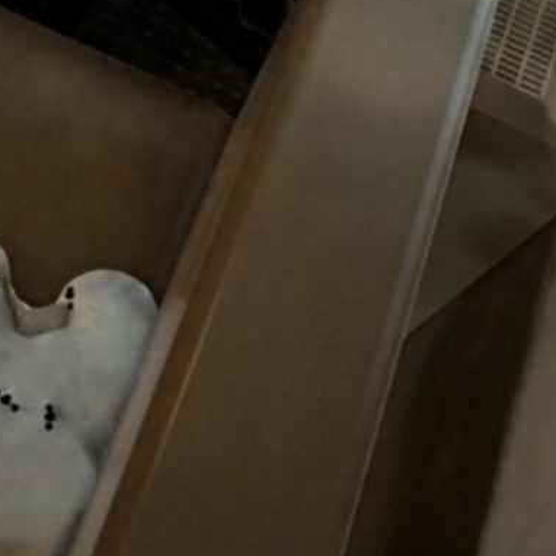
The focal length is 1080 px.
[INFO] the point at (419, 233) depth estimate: 54.8 cm
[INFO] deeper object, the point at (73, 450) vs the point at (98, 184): The point at (98, 184)
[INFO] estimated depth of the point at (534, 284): 75.0 cm
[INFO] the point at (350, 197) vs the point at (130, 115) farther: The point at (130, 115)
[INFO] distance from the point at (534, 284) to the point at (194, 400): 34.3 cm
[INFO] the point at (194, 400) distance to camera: 48.5 cm
